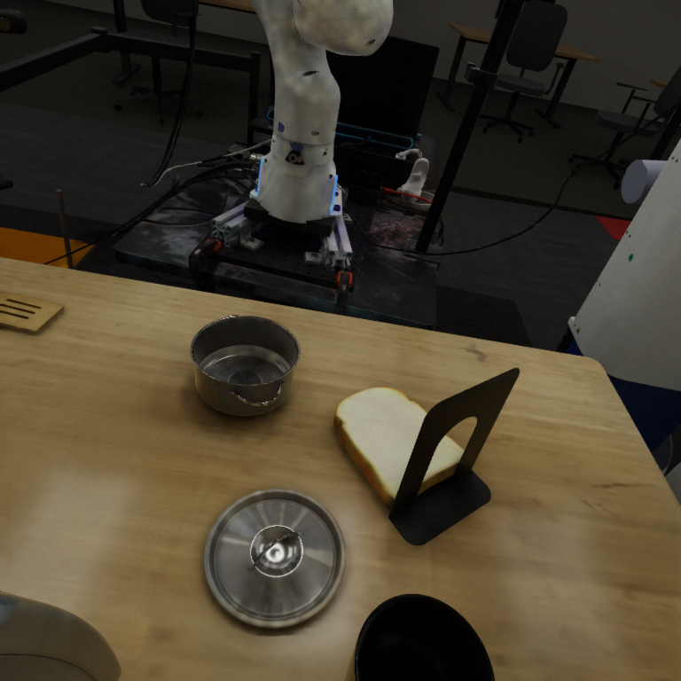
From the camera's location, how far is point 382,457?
1.562ft

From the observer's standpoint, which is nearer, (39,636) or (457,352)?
(39,636)

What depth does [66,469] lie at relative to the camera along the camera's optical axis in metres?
0.438

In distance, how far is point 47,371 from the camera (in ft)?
1.724

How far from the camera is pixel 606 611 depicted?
1.362 feet

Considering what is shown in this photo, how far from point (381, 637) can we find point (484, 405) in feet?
0.683

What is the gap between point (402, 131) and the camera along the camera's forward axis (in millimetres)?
1242

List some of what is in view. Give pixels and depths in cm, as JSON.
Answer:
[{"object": "wooden spatula", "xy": [29, 317], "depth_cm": 57.9}, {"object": "silver metal lid", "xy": [248, 559], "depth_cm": 39.3}, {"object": "silver metal container", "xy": [249, 380], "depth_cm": 56.3}, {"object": "white hand controller", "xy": [423, 166], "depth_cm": 113.0}, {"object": "black bookend", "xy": [417, 517], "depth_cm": 45.6}]

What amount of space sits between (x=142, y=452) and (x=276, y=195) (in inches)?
21.74

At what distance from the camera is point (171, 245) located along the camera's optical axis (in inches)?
34.65

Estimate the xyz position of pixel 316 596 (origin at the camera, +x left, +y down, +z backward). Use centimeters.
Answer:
(2.0, 21.1, -38.4)

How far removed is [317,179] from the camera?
845mm

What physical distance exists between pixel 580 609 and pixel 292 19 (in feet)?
2.703

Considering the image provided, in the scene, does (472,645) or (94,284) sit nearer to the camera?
(472,645)

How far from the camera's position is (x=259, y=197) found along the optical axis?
90.0 cm

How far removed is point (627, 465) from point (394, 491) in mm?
308

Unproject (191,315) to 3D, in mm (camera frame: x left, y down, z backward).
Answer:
(205, -35, -644)
